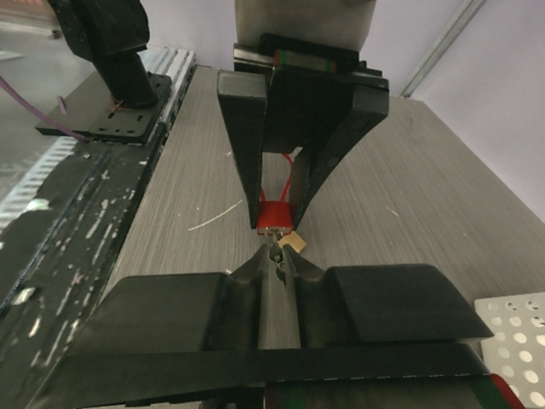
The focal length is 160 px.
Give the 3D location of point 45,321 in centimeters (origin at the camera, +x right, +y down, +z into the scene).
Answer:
(-19.8, 10.2, 14.3)

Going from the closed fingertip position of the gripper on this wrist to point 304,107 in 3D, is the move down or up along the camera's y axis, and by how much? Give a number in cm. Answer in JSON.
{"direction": "up", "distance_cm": 8.9}

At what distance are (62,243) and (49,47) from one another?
20.14 inches

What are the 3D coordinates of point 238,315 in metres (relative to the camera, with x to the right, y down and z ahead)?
(-0.009, 0.029, 0.042)

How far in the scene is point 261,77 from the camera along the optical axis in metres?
0.072

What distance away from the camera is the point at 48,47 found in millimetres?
364

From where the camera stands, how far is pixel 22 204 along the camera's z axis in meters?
0.187

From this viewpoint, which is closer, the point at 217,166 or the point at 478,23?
the point at 217,166

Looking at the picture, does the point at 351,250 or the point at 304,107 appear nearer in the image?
the point at 304,107

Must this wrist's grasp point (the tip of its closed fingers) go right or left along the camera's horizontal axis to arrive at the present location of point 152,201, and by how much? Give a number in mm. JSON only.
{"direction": "left", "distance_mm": 161}

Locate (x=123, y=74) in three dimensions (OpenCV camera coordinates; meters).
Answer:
(-0.216, -0.188, 0.237)

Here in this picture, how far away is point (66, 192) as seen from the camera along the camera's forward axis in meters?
0.201

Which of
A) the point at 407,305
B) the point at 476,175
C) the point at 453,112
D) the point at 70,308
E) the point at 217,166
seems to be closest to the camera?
the point at 407,305

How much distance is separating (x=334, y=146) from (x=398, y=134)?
1.411 ft

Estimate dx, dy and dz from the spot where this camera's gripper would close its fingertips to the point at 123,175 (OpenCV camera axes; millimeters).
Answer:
(-211, -72, 90)

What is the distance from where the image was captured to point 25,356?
0.430 feet

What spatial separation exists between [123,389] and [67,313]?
22.3 centimetres

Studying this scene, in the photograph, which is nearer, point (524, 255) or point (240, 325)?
point (240, 325)

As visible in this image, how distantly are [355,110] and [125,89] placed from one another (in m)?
0.343

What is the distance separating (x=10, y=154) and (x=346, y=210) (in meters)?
0.471

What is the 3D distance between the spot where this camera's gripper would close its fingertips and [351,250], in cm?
13.9

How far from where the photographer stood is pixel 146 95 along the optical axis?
0.272 meters

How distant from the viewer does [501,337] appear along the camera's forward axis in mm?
193

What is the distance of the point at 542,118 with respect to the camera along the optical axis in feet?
1.108

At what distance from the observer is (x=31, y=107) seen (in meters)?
0.195

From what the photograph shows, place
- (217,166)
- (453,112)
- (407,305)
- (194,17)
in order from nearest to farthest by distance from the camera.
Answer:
(407,305) < (217,166) < (194,17) < (453,112)

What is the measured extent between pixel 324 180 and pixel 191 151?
0.239m
